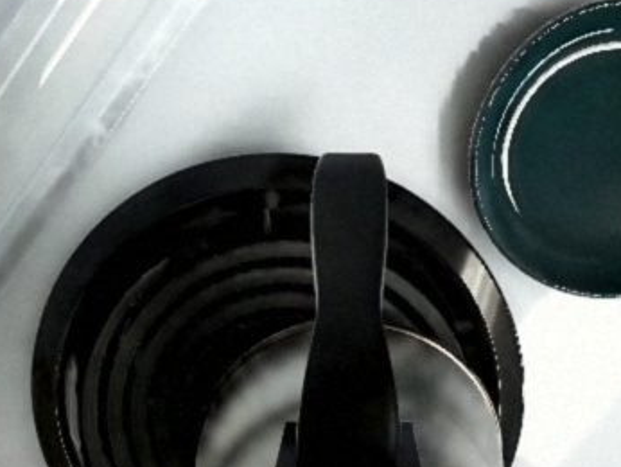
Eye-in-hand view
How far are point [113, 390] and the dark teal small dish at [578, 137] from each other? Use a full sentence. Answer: A string stretched from point [113, 390] to the dark teal small dish at [578, 137] would measure 251 millimetres.
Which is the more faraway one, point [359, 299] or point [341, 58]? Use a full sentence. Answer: Seen from the camera, of point [359, 299] and point [341, 58] the further one is point [341, 58].
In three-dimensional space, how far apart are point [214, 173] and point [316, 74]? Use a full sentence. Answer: Going straight from point [214, 173] to point [316, 74] covers 66 millimetres.
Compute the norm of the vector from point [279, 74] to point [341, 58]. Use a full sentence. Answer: The actual distance between point [279, 74] and point [341, 58] is close to 30 millimetres.
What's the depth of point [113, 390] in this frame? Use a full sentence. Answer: Point [113, 390] is at a depth of 275 millimetres.
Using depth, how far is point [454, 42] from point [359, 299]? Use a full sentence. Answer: Going straight from point [454, 42] to point [359, 299] covers 151 millimetres.
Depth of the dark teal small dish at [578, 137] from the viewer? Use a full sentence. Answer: The depth of the dark teal small dish at [578, 137] is 242 millimetres.
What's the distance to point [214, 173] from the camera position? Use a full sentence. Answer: Point [214, 173] sits 257 millimetres from the camera.
